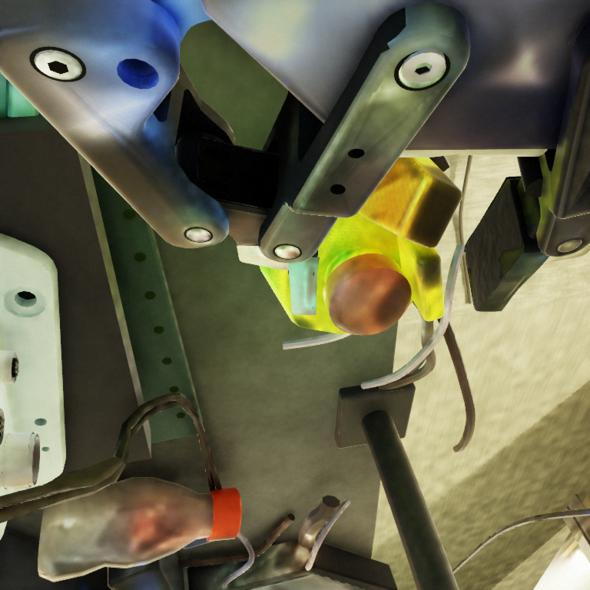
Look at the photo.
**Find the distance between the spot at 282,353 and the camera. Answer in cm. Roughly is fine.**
Approximately 38 centimetres.

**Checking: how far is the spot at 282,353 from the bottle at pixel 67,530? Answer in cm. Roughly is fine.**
Approximately 18 centimetres.

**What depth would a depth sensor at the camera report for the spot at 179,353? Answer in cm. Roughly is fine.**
Approximately 34 centimetres.

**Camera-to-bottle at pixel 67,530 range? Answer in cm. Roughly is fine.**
Approximately 37 centimetres.

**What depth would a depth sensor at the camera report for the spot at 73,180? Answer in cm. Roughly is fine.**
Approximately 22 centimetres.

